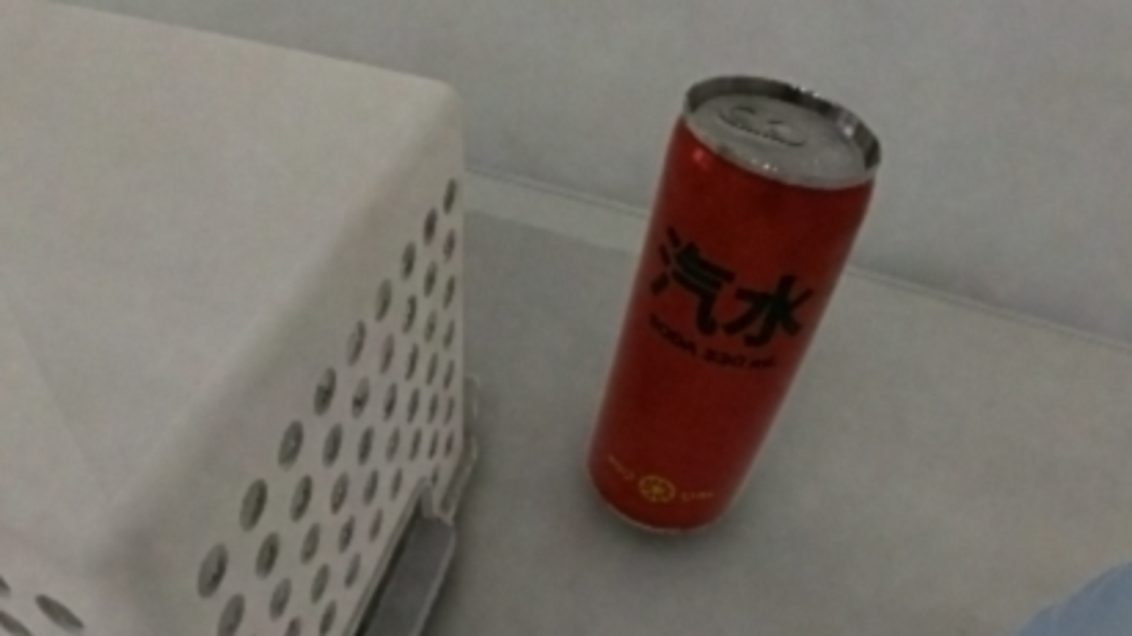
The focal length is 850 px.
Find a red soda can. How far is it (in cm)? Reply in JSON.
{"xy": [761, 306], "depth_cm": 21.0}
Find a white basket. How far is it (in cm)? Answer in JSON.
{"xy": [114, 356], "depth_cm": 12.5}
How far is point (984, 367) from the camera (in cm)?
36.2
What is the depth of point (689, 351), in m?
0.225
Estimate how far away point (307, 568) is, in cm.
16.3
